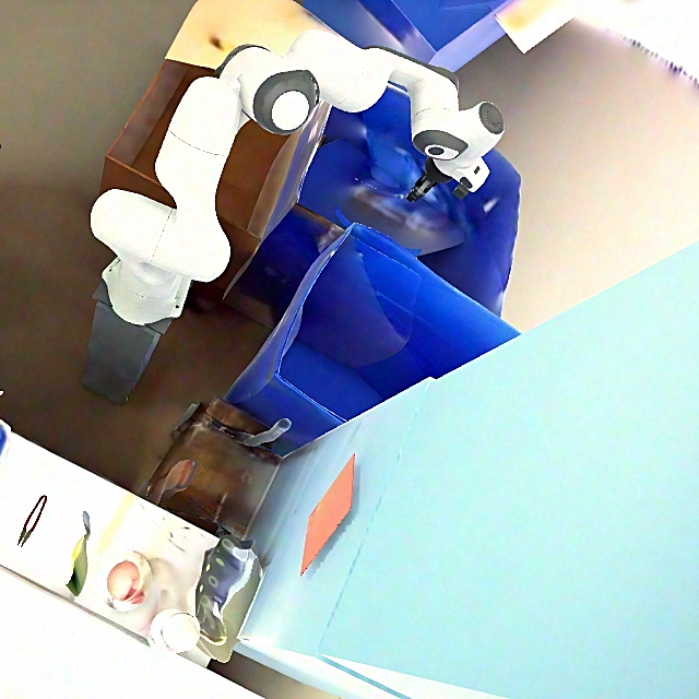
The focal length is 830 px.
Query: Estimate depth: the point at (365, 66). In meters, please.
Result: 1.47 m
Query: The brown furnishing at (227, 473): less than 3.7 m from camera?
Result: Yes
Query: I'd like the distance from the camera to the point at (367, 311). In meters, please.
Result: 2.32 m
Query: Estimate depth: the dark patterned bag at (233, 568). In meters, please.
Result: 1.65 m
